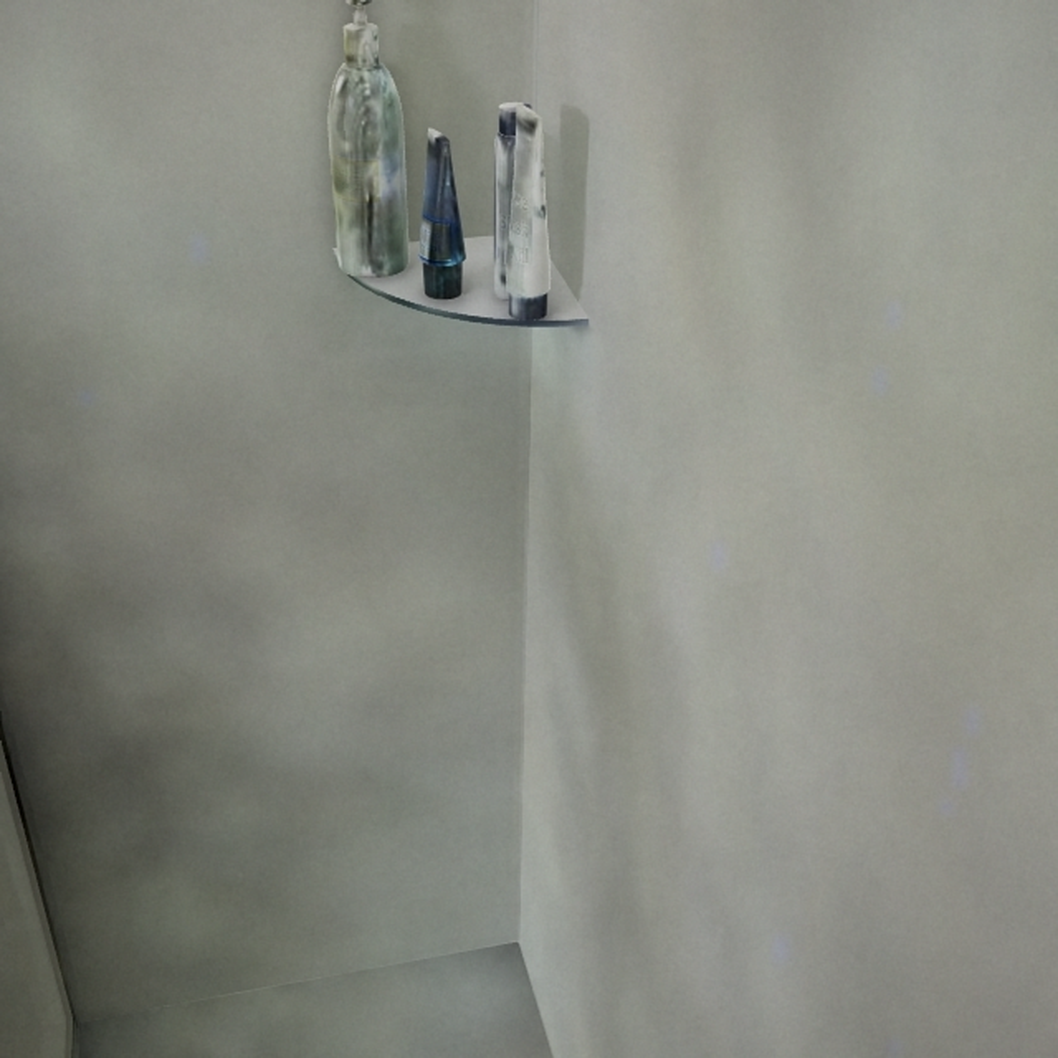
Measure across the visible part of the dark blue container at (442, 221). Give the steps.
True span ≈ 16.9 cm
Endpoints: (442, 134), (442, 299)
Span in the image = 299 − 134 = 165 px
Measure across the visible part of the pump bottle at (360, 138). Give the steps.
True span ≈ 7.7 cm
Endpoints: (329, 141), (404, 136)
Span in the image = √((404 − 329)² + (141 − 136)²) = 75 px
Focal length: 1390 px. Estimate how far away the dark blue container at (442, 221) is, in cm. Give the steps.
Depth = focal length × true span / span in the image = 1390 × 16.9 / 165 = 142.4 cm
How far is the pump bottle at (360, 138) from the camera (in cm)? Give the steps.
Depth = focal length × true span / span in the image = 1390 × 7.7 / 75 = 142.7 cm
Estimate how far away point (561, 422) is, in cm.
157.8
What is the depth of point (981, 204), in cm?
68.4
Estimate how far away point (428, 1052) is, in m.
2.104
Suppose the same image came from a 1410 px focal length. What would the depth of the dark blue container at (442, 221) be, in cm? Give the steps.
Depth = focal length × true span / span in the image = 1410 × 16.9 / 165 = 144.4 cm
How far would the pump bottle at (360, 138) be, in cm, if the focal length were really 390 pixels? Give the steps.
Depth = focal length × true span / span in the image = 390 × 7.7 / 75 = 40.0 cm
